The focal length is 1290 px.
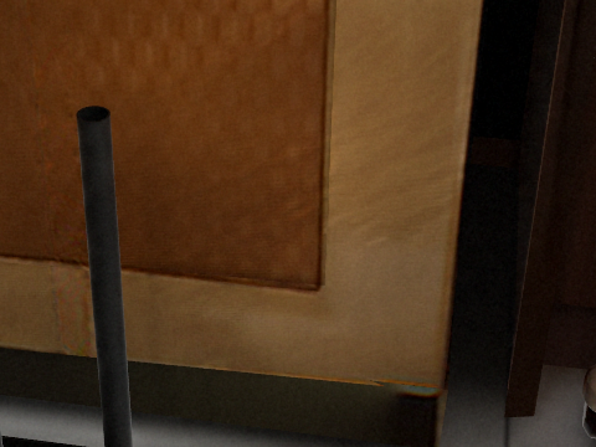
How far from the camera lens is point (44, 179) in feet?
2.614

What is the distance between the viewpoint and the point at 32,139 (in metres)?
0.781

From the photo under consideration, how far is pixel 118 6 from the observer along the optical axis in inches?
28.37

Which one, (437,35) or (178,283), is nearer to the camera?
(437,35)

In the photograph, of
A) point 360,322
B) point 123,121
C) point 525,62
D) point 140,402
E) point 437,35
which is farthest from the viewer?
point 525,62

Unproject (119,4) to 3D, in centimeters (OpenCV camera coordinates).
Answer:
(-9.9, -12.2, 72.0)

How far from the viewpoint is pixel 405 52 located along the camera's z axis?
704mm

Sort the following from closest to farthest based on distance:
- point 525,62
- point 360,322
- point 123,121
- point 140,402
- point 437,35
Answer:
point 437,35 < point 123,121 < point 360,322 < point 140,402 < point 525,62

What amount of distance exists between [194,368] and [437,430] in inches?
6.59

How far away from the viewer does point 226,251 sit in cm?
80.9

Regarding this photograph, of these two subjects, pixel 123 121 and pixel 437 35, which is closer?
pixel 437 35

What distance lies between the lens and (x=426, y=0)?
2.247 ft

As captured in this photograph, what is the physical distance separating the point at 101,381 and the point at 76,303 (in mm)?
68

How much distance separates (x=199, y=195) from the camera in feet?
2.581

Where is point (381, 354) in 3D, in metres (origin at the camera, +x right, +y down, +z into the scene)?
(0.054, 0.084, 0.829)

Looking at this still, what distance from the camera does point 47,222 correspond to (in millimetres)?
816

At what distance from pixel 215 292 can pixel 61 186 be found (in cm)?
11.7

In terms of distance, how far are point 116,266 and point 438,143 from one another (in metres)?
0.199

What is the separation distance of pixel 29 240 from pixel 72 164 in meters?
0.070

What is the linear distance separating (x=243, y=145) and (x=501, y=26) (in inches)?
20.41

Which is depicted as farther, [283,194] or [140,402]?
[140,402]

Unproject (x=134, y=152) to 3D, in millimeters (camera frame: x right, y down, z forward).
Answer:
(-98, -43, 775)

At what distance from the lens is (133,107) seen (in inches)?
29.81
